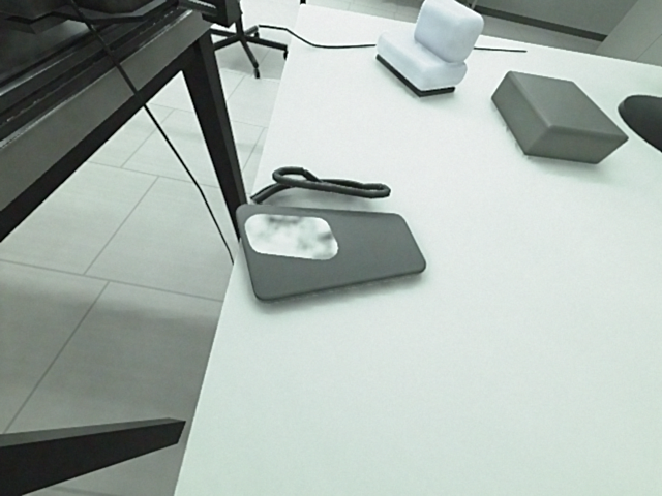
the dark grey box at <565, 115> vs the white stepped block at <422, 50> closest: dark grey box
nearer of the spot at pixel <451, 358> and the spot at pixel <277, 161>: spot at pixel <451, 358>
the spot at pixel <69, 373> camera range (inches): 27.6
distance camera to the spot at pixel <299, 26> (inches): 15.1
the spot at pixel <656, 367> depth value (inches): 6.4
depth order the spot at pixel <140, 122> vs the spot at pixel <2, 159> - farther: spot at pixel <140, 122>
